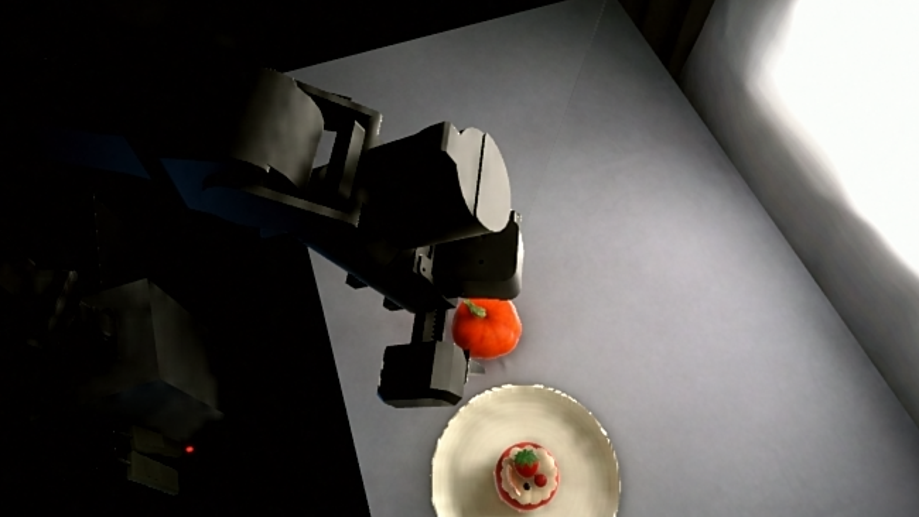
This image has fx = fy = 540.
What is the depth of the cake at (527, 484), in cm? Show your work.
True size ≈ 6.7 cm
Edges: (521, 442), (531, 511)
Size in the image = √((531 - 521)² + (511 - 442)²) = 70 px
Depth = focal length × true size / size in the image = 540 × 6.7 / 70 = 51.7 cm
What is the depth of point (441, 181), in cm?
27.5
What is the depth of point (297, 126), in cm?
27.6
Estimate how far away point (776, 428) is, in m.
0.613
